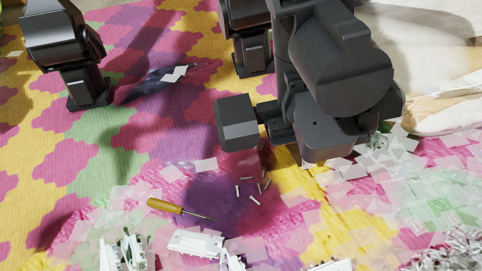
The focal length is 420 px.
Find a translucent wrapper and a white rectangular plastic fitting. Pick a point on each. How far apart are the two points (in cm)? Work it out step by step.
Translucent wrapper: pixel (453, 174), depth ~ 47.0 cm
White rectangular plastic fitting: pixel (184, 240), depth ~ 42.8 cm
Gap in the image plane ~ 29.9 cm
Depth gap = 47.0 - 42.8 = 4.2 cm
Distance = sqrt(gap in the image plane**2 + depth gap**2) = sqrt(29.9**2 + 4.2**2) = 30.2 cm
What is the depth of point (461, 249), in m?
0.395
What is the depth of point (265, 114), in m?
0.424
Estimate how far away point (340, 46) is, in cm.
27.3
